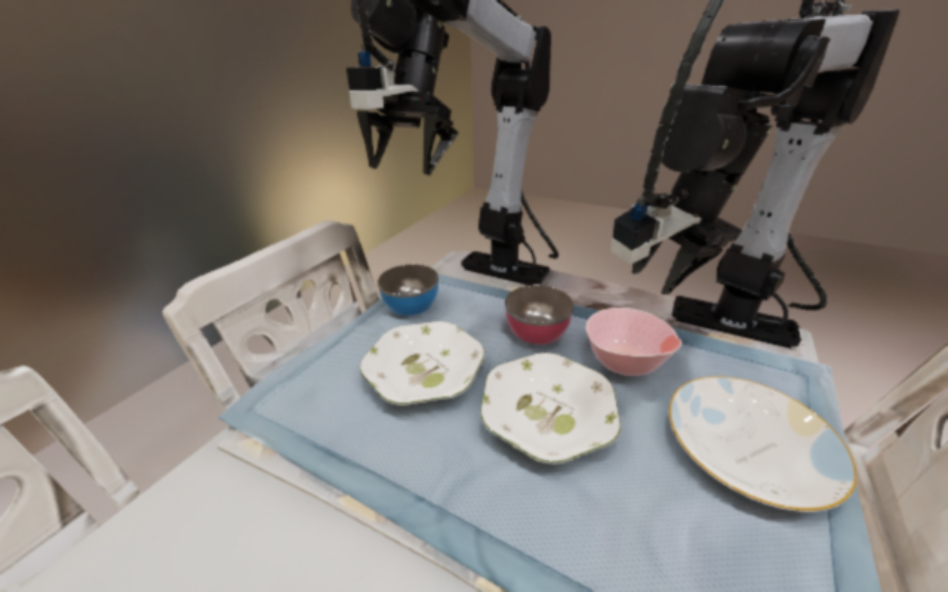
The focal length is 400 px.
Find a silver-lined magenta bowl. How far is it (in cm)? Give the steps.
Location: (541, 315)
Endpoints: (505, 315), (571, 315)
Apparent size = 571 − 505 = 66 px
Real size ≈ 12.1 cm
Distance = focal length × real size / apparent size = 400 × 12.1 / 66 = 73.3 cm
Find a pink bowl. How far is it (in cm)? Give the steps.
Location: (622, 335)
Endpoints: (603, 309), (657, 368)
Apparent size = √((657 − 603)² + (368 − 309)²) = 80 px
Real size ≈ 13.4 cm
Distance = focal length × real size / apparent size = 400 × 13.4 / 80 = 67.0 cm
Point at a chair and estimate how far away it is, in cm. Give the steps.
Location: (270, 268)
Endpoints: (188, 358), (362, 248)
Apparent size = √((362 − 188)² + (358 − 248)²) = 206 px
Real size ≈ 37.0 cm
Distance = focal length × real size / apparent size = 400 × 37.0 / 206 = 71.8 cm
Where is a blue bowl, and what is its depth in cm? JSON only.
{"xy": [411, 281], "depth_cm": 85.3}
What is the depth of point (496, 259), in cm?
89.4
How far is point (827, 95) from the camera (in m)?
0.513
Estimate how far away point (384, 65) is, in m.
0.503
